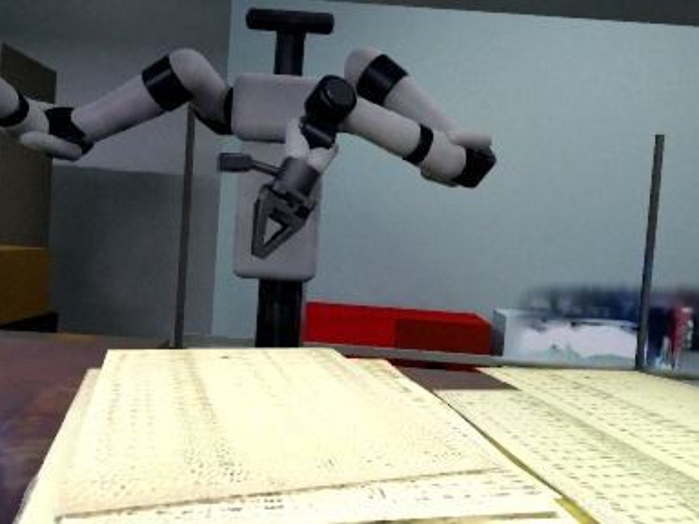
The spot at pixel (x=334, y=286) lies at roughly 2.151 m from the camera.
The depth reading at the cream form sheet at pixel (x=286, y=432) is 0.287 m.
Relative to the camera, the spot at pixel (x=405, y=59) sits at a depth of 2.105 m.
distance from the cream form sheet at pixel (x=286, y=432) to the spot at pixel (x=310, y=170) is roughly 0.508 m
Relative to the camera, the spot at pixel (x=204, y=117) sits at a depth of 1.108 m.
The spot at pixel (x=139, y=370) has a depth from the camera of 0.389 m.
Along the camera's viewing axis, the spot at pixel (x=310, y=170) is 0.744 m out.
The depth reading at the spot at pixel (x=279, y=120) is 1.039 m.
